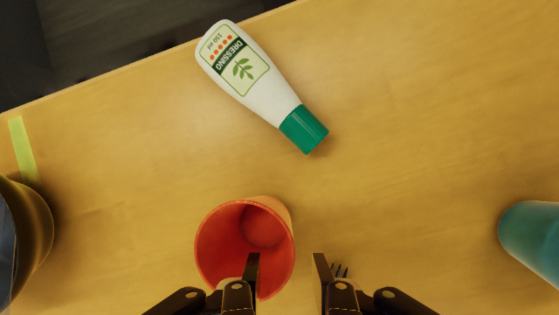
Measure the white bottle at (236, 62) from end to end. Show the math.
Actual size ≈ 10.7 cm
Opposite edges: (206, 32), (288, 115)
Apparent size = √((288 − 206)² + (115 − 32)²) = 117 px
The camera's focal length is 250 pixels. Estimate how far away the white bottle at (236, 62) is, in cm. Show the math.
Depth = focal length × actual size ÷ apparent size = 250 × 10.7 ÷ 117 = 22.9 cm
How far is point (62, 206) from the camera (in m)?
0.302
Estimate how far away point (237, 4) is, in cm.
102.6
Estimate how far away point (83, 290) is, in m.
0.301
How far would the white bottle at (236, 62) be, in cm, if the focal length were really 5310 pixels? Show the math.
Depth = focal length × actual size ÷ apparent size = 5310 × 10.7 ÷ 117 = 485.6 cm
